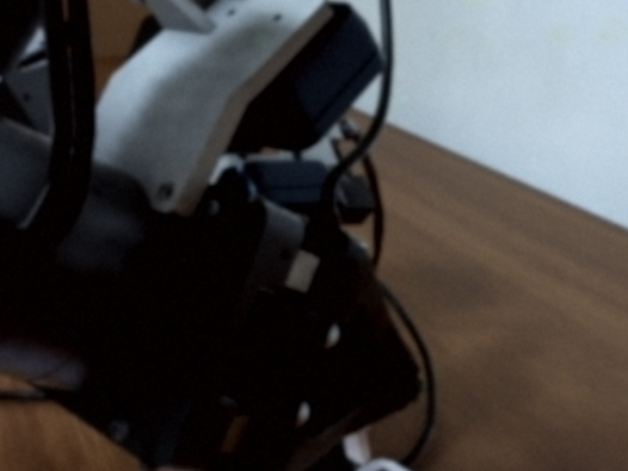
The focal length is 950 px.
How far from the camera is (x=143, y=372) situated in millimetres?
230

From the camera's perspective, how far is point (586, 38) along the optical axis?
743 millimetres

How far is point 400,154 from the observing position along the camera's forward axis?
928 millimetres

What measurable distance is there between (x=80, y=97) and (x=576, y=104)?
649mm

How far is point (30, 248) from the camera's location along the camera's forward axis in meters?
0.203

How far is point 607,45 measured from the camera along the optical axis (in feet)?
2.372

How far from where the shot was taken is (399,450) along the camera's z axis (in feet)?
1.461

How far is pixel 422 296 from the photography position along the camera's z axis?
1.995 feet

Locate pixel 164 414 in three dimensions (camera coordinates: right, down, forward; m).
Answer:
(-0.033, 0.040, 0.221)

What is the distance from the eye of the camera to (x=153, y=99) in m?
0.249

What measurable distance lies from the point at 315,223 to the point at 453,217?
0.518 meters

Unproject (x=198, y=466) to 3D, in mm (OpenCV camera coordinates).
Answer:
(-26, 52, 222)

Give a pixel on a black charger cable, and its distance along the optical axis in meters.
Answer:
(350, 160), 0.296 meters
